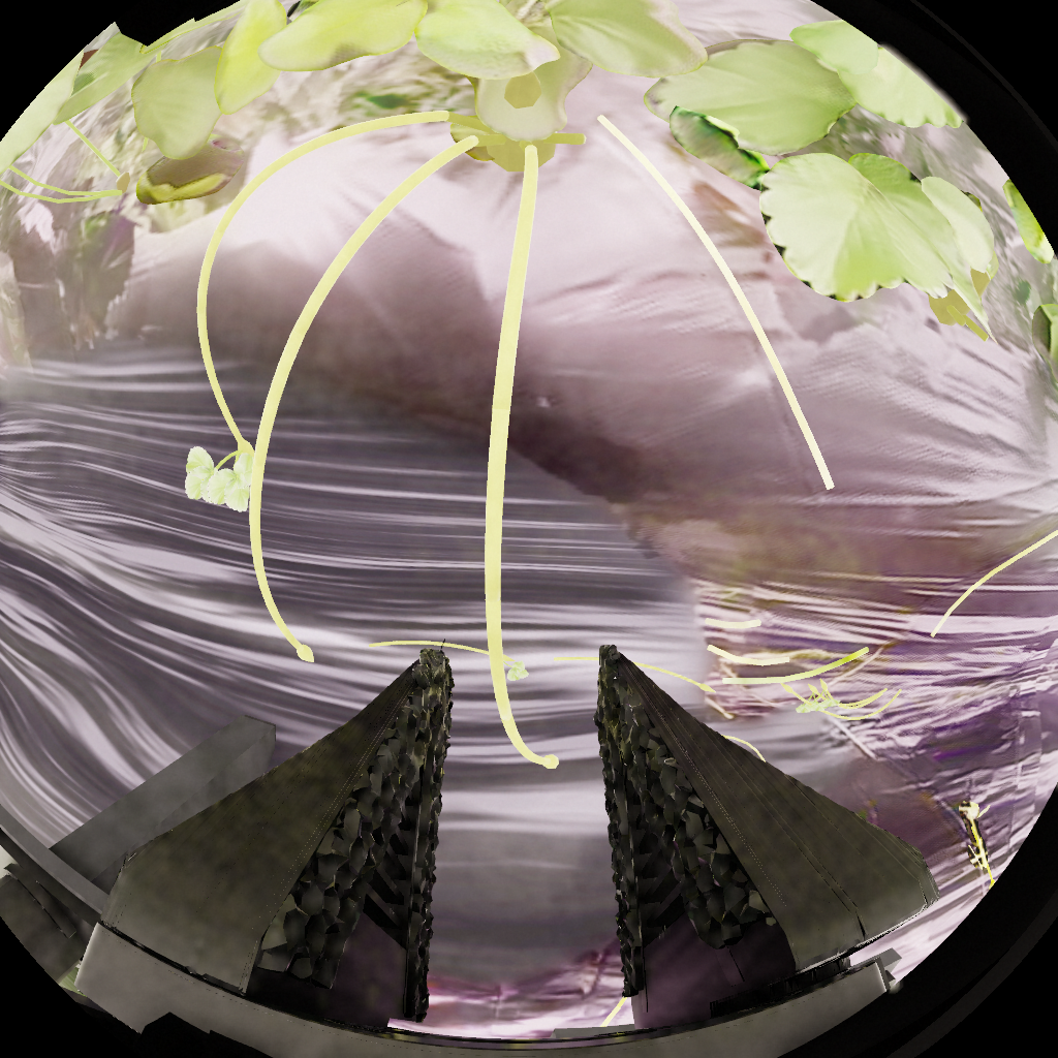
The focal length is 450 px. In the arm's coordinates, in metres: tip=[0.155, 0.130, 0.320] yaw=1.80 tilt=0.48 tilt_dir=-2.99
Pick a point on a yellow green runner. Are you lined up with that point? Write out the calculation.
Yellow green runner: pixel (509, 319)
Going straight down, the gripper lands at: (508, 567)
Gap right in the image ~ -0.003 m
Gap up in the image ~ 0.076 m
Image right, in the arm's axes = (cos(yaw), sin(yaw)) = (cos(1.80), sin(1.80)) = (-0.227, 0.974)
Image up, in the arm's axes = (-sin(yaw), cos(yaw)) = (-0.974, -0.227)
Move = gap right * image right + gap up * image up = -0.003 * (-0.227, 0.974) + 0.076 * (-0.974, -0.227) = (-0.073, -0.020) m
Goal = tip + move = (0.155, 0.130) + (-0.073, -0.020) = (0.082, 0.110) m
Length of the move = sqrt((-0.073)**2 + (-0.020)**2) = 0.076 m
Lined up (within 0.02 m)? 0.076 >= 0.02, so no
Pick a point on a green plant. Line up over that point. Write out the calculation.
Green plant: pixel (203, 475)
Going straight down, the gripper lands at: (508, 567)
Gap right in the image ~ -0.143 m
Gap up in the image ~ 0.058 m
Image right, in the arm's axes = (cos(yaw), sin(yaw)) = (cos(1.80), sin(1.80)) = (-0.227, 0.974)
Image up, in the arm's axes = (-sin(yaw), cos(yaw)) = (-0.974, -0.227)
Move = gap right * image right + gap up * image up = -0.143 * (-0.227, 0.974) + 0.058 * (-0.974, -0.227) = (-0.024, -0.152) m
Goal = tip + move = (0.155, 0.130) + (-0.024, -0.152) = (0.131, -0.022) m
Length of the move = sqrt((-0.024)**2 + (-0.152)**2) = 0.154 m
Lined up before the move (within 0.02 m)? 0.154 >= 0.02, so no
